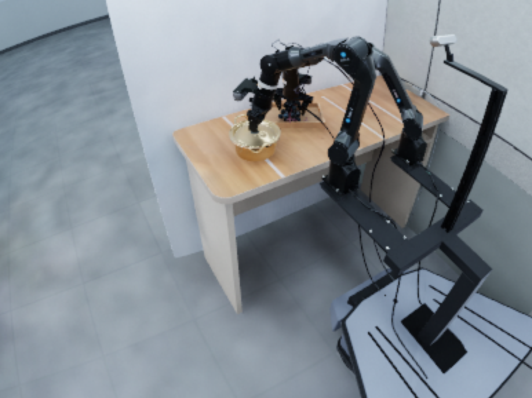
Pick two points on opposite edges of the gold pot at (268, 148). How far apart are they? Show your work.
Physical size ≈ 12.8 cm
Edge pixels: (235, 150), (275, 149)
Size in pixels = √((275 - 235)² + (150 - 149)²) = 40 px
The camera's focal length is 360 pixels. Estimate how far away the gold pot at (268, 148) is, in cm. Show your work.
Distance from the camera = focal length × physical size / size in pixels = 360 × 12.8 / 40 = 115.2 cm
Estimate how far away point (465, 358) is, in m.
0.963
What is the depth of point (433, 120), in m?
1.283
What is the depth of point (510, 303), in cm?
122.8
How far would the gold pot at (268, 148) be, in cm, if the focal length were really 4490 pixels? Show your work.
Distance from the camera = focal length × physical size / size in pixels = 4490 × 12.8 / 40 = 1436.8 cm
